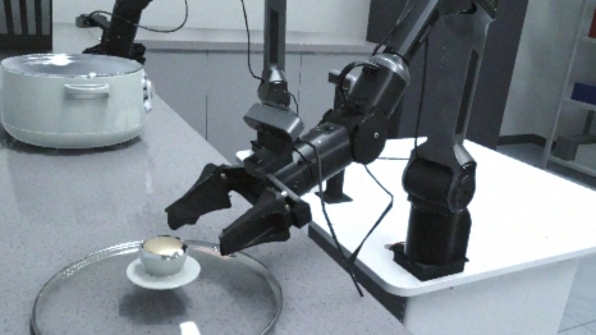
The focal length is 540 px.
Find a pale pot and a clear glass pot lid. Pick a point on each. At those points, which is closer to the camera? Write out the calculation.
Pale pot: pixel (64, 99), depth ≈ 88.1 cm
Clear glass pot lid: pixel (233, 302), depth ≈ 50.5 cm
Comparison: 50.5 < 88.1
Closer to the camera: clear glass pot lid
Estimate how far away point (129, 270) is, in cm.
51.8
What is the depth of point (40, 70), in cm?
102.7
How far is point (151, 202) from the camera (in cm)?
76.4
